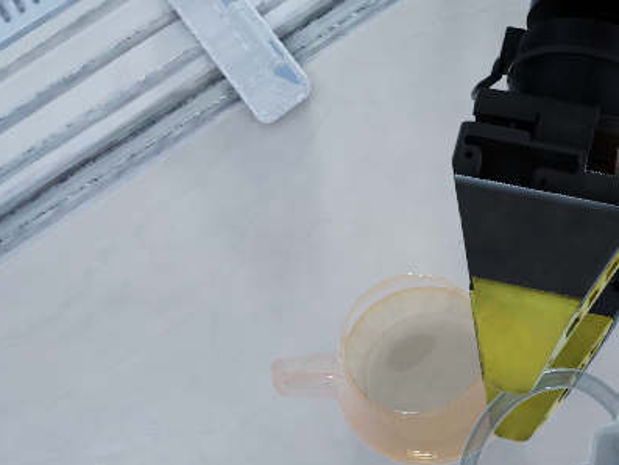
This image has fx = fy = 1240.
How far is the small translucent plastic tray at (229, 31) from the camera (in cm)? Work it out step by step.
Real size: about 3.9 cm
Opposite edges: (205, 50), (256, 11)
Apparent size = sqrt((256 - 205)^2 + (50 - 11)^2) = 64 px
Depth = focal length * real size / apparent size = 1240 * 3.9 / 64 = 75.6 cm
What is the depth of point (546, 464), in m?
0.690
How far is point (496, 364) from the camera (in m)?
0.401
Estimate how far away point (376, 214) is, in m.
0.732
